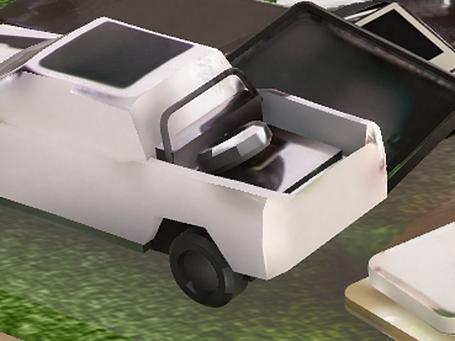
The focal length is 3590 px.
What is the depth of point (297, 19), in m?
1.893
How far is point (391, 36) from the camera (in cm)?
187.7
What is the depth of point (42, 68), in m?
1.714
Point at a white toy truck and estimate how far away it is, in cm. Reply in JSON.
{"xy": [93, 127], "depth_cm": 169.1}
